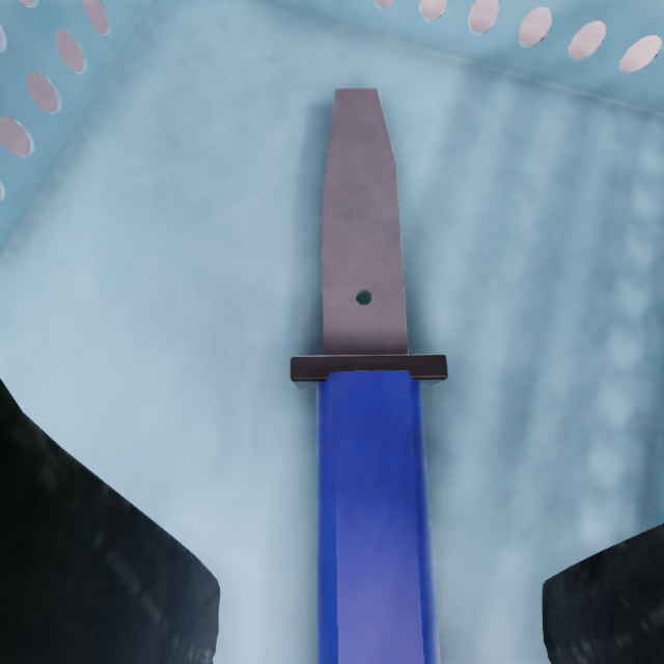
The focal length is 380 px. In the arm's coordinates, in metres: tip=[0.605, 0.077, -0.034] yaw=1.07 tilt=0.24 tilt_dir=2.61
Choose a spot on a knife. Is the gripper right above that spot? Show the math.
Knife: at (392, 593)
Where the gripper would land: (372, 551)
Gap right in the image ≈ 0.004 m
Gap up in the image ≈ -0.007 m
Image right, in the arm's axes = (cos(yaw), sin(yaw)) = (cos(1.07), sin(1.07)) = (0.480, 0.877)
Image up, in the arm's axes = (-sin(yaw), cos(yaw)) = (-0.877, 0.480)
Move = gap right * image right + gap up * image up = 0.004 * (0.480, 0.877) + (-0.007) * (-0.877, 0.480) = (0.008, 0.000) m
Goal = tip + move = (0.605, 0.077) + (0.008, 0.000) = (0.613, 0.077) m
Distance to move = sqrt(0.008^2 + 0.000^2) = 0.008 m
Lined up (within 0.02 m)? 0.008 < 0.02, so yes
